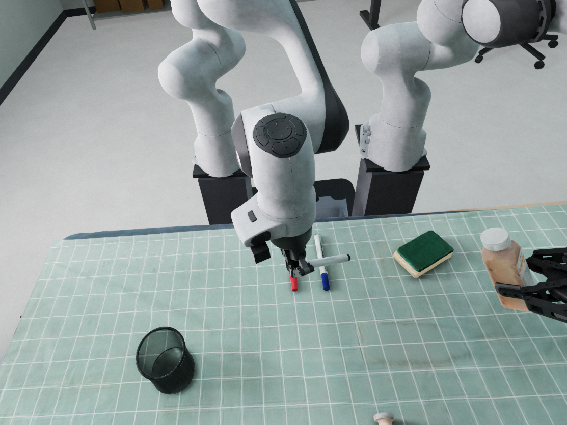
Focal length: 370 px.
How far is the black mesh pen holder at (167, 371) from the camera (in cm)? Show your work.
Real size ≈ 12.7 cm
Opposite edges: (143, 336), (189, 382)
Size in the image = √((189 - 143)² + (382 - 336)²) = 65 px
Distance = focal length × real size / size in the image = 370 × 12.7 / 65 = 72.3 cm
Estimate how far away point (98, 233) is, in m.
0.993
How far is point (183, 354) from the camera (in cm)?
65.0
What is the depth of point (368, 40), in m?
0.833
